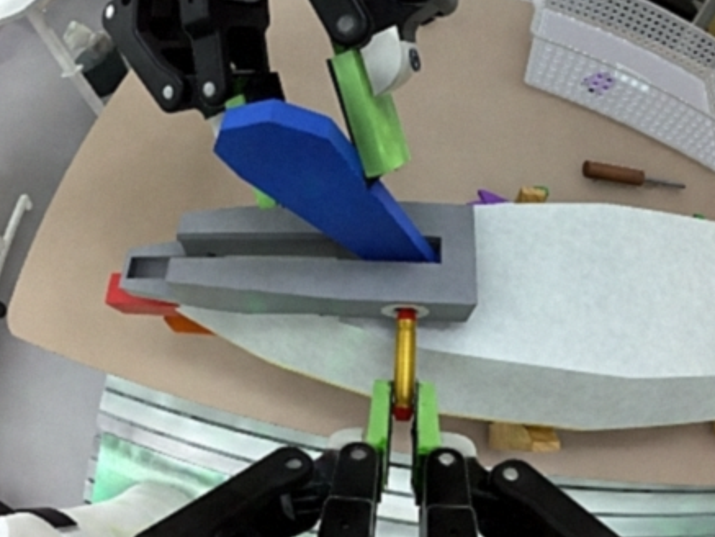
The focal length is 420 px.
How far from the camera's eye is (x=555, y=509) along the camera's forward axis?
87mm

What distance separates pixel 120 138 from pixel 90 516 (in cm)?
39.2

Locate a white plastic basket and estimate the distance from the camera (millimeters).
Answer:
[568,46], 341 millimeters

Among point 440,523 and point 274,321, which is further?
point 274,321

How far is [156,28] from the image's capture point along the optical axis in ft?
0.434

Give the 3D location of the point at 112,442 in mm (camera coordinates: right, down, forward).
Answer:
(-299, 198, 417)

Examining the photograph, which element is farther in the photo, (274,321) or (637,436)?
(637,436)

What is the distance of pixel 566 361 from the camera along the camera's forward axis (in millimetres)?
165

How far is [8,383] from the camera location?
1233 millimetres

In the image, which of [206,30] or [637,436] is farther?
[637,436]

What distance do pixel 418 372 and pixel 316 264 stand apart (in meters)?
0.067

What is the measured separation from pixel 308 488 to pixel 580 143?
1.371 feet

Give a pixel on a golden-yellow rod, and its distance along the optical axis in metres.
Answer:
(408, 315), 0.163 metres

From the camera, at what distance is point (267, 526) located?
0.110 meters

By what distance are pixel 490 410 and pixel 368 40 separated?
0.555 ft

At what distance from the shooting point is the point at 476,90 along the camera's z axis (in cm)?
41.6

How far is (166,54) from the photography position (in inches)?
5.18

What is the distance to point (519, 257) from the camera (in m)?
0.185

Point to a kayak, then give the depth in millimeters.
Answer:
(527,321), 173 millimeters

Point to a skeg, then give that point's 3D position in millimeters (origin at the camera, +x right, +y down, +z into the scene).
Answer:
(269,144), at (-22, -31, 102)

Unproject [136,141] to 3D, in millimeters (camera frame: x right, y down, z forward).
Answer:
(-250, -147, 421)
